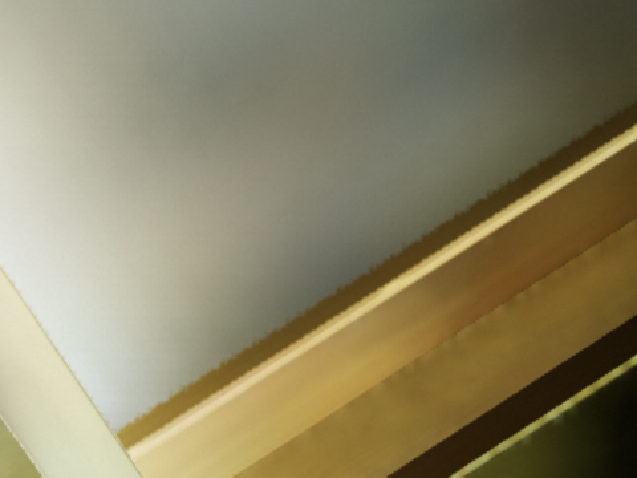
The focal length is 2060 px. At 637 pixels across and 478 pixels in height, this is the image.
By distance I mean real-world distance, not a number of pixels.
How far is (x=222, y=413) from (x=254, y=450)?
30 mm

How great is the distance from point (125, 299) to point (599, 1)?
0.954 ft

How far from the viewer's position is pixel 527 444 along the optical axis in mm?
1059

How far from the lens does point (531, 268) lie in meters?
1.113

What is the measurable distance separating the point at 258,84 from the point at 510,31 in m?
0.137

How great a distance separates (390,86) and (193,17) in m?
0.113

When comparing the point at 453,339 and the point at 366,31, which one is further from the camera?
the point at 453,339

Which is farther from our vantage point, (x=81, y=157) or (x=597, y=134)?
(x=597, y=134)

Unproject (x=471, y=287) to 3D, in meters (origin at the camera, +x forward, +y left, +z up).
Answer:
(1.105, -0.082, -0.026)

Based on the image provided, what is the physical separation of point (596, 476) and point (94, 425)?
10.36 inches

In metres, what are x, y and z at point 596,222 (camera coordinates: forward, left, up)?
(1.115, -0.151, 0.009)

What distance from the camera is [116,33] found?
3.266ft

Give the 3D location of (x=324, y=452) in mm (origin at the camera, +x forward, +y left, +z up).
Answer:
(1078, -3, -112)

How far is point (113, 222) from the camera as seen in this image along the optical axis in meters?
1.032

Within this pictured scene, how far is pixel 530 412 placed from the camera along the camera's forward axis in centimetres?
104.2

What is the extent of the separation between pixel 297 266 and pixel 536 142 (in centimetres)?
14.4

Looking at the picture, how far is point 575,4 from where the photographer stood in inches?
42.10

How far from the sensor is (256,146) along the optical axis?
41.00 inches

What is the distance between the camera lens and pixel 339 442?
107.8 cm

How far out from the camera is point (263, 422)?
1095 millimetres
